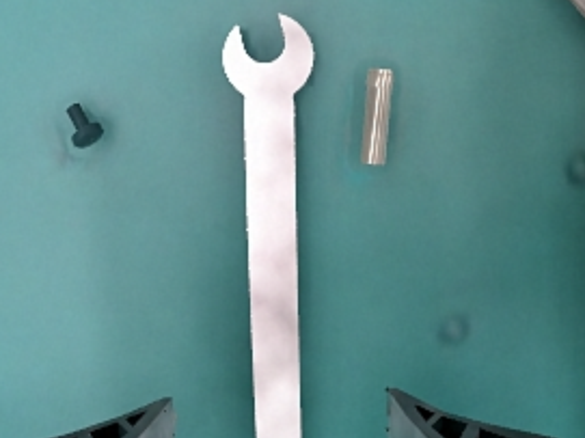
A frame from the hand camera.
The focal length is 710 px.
[request] Is the distance from the camera to the point at (x=260, y=285) smaller than the distance from the camera to the point at (x=152, y=415)?
[reply] no
[request] What's the distance between the point at (x=247, y=85) and the small metal cylinder at (x=374, y=89)?
[reply] around 2.4 centimetres
[request] Depth reading at the small metal cylinder at (x=374, y=89)?
[reply] around 13.5 centimetres
[request] How far back from the lens is the point at (x=247, y=85)?
[reply] around 13.4 centimetres
[request] Work out how far the point at (x=279, y=57) is from the camera's viewpoint.
[reply] around 13.4 centimetres
[request] What is the depth value of the point at (x=273, y=208)?
[reply] around 13.8 centimetres
